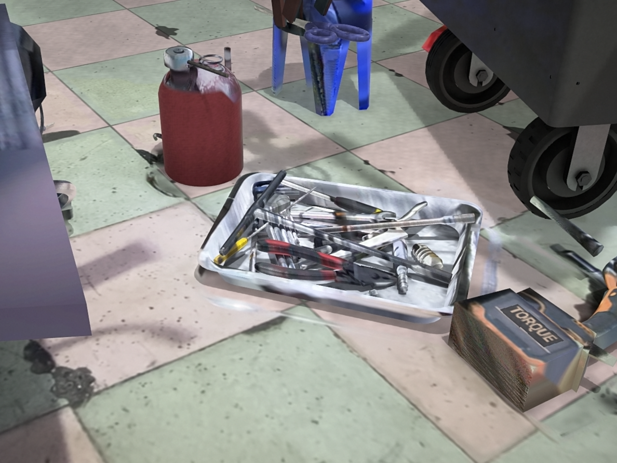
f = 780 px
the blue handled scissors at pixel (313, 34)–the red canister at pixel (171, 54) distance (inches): 8.3
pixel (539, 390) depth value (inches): 31.7
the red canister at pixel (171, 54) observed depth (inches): 42.7
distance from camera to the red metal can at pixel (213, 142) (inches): 45.1
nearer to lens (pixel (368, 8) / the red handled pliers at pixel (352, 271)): red handled pliers at pixel (352, 271)
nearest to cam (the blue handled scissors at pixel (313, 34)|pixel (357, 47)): blue handled scissors at pixel (313, 34)
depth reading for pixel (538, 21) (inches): 37.0
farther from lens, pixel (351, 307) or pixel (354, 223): pixel (354, 223)
